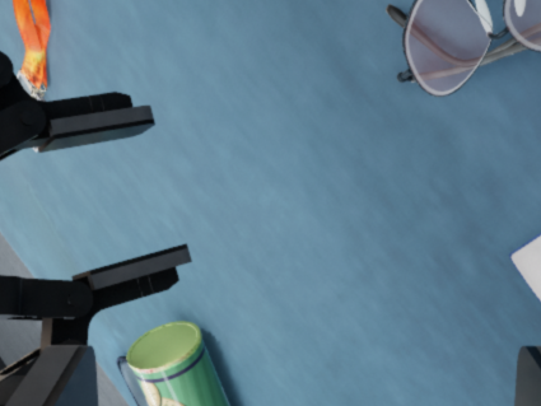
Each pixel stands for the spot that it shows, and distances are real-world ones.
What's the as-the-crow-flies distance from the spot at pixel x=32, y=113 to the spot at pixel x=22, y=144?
1.4 centimeters

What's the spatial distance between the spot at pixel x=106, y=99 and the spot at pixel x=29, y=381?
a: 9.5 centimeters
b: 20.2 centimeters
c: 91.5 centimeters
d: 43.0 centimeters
b

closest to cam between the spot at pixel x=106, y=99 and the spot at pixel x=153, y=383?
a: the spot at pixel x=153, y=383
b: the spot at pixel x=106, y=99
b

